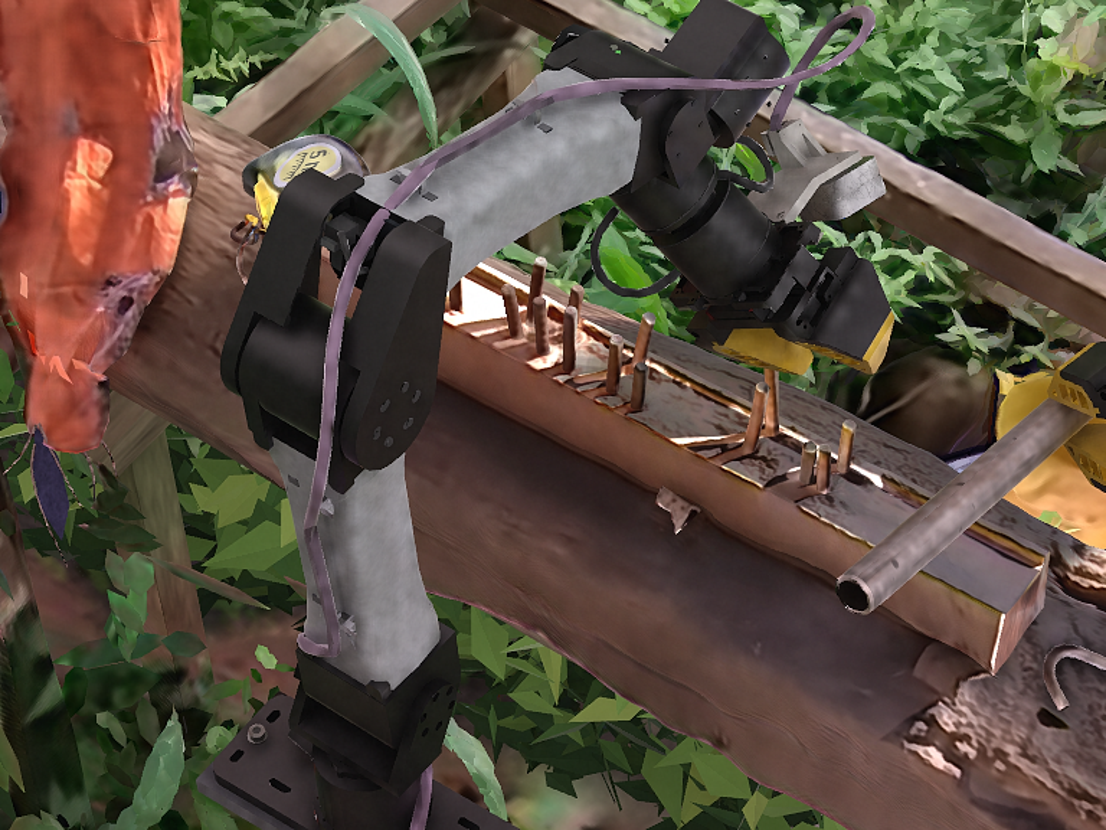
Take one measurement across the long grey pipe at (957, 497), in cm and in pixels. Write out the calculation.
Actual size ≈ 2.7 cm
Opposite edges: (946, 485), (976, 520)
Size in the image = √((976 − 946)² + (520 − 485)²) = 46 px
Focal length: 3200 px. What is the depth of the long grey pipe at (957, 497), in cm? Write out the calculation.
Distance = focal length × actual size ÷ size in the image = 3200 × 2.7 ÷ 46 = 187.8 cm
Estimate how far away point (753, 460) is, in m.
2.008
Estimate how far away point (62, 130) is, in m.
2.242
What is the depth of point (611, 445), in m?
2.068
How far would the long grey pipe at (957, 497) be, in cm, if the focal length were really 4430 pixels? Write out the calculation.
Distance = focal length × actual size ÷ size in the image = 4430 × 2.7 ÷ 46 = 260.0 cm
